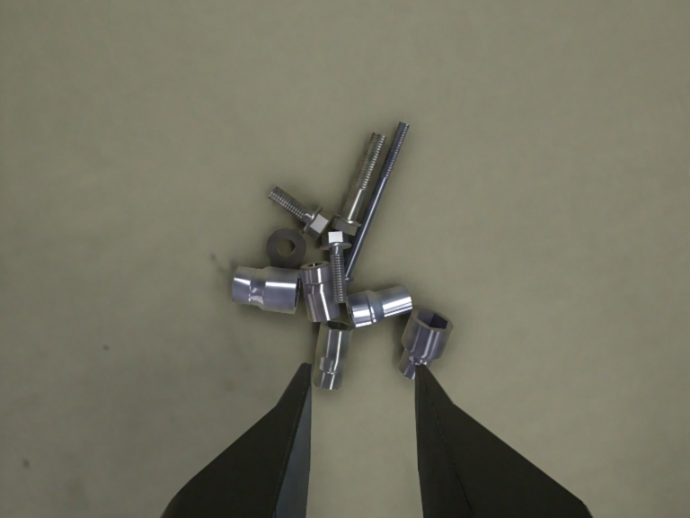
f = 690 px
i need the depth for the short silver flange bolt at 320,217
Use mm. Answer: about 254 mm
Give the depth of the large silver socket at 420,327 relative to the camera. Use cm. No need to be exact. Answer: about 26 cm
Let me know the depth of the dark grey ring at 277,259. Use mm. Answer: about 262 mm
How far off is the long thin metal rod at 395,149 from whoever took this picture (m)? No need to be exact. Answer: about 0.26 m
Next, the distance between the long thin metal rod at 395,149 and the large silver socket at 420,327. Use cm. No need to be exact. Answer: about 7 cm
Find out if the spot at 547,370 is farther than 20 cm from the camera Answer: yes
